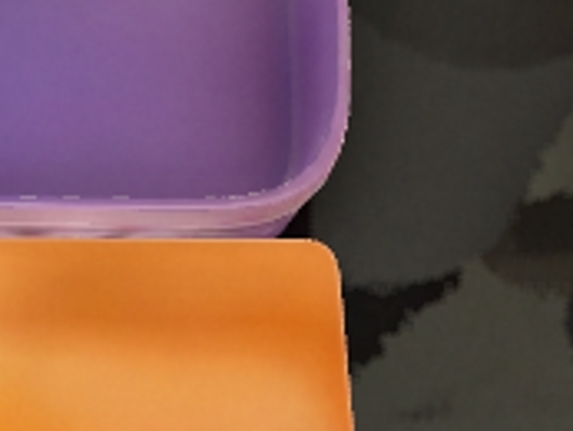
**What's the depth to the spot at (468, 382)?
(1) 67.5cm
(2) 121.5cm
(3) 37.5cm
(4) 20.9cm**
4

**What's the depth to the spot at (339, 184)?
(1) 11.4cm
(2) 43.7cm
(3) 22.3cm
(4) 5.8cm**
3

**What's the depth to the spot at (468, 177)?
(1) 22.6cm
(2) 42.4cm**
1

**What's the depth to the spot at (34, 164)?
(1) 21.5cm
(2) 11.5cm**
1

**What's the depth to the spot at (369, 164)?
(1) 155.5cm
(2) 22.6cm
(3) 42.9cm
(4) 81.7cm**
2

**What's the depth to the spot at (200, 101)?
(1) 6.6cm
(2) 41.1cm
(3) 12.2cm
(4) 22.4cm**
4

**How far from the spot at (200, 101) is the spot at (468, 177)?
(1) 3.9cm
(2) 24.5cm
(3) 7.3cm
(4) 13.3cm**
1

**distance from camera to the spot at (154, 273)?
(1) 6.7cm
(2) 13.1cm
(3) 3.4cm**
2

